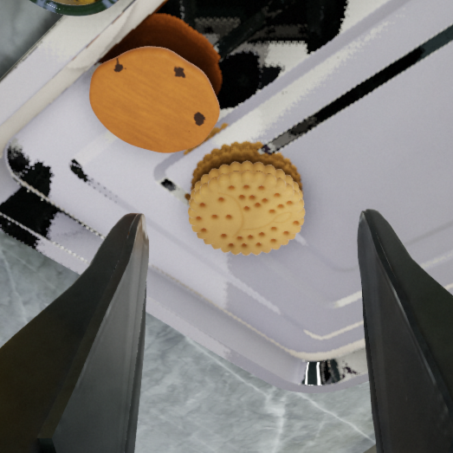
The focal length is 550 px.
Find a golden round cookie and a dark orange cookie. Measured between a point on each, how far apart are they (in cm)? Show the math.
Golden round cookie: at (245, 222), depth ≈ 22.7 cm
Dark orange cookie: at (165, 112), depth ≈ 18.7 cm
Difference across the image ≈ 4.7 cm
Depth difference = 22.7 - 18.7 = 4.0 cm
Straight-line distance = sqrt(difference across the image^2 + depth difference^2) = sqrt(4.7^2 + 4.0^2) = 6.2 cm
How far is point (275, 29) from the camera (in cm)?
17.7
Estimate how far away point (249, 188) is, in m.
0.214
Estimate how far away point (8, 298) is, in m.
0.288
